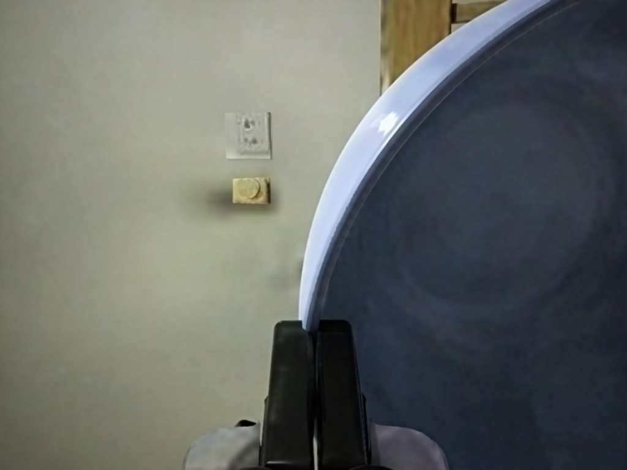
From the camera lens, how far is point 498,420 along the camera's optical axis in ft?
0.595

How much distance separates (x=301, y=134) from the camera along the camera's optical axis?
1.494 meters

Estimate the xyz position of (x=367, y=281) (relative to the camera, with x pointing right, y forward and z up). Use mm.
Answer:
(17, 174, -15)

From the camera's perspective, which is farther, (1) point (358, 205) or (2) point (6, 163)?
(2) point (6, 163)

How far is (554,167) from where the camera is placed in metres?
0.178

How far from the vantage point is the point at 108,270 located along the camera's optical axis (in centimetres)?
159.0

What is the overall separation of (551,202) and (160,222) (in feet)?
4.814

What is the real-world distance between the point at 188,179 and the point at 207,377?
0.580 metres

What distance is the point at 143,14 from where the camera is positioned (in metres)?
1.479

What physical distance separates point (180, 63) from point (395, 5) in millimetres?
875

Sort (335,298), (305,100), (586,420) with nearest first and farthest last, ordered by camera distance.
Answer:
(335,298), (586,420), (305,100)

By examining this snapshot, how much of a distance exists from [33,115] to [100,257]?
17.12 inches

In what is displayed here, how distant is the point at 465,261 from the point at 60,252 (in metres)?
1.608

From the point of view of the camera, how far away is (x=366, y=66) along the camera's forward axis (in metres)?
1.456

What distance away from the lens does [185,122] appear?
1.513 m

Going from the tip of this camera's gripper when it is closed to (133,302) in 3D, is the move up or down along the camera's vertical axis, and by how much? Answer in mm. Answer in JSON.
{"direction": "down", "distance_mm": 172}

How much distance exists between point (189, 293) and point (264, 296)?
0.216 metres

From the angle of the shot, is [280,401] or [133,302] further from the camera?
[133,302]

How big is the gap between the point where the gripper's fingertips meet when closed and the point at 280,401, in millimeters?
27

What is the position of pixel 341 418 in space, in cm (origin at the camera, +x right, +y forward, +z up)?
(0.4, 8.4, -2.8)

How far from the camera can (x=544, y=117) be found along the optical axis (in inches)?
6.63

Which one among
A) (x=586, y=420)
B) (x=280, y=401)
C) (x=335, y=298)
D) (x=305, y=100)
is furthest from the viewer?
(x=305, y=100)

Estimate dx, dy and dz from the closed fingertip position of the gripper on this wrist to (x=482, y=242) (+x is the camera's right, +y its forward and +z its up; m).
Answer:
(0.057, 0.072, 0.022)

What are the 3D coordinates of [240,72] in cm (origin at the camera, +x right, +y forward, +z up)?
(-19.5, 148.2, 43.7)

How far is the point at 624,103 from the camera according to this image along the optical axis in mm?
164

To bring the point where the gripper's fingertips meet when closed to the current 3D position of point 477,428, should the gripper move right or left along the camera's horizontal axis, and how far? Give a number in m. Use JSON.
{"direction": "right", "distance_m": 0.053}

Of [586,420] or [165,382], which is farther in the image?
[165,382]
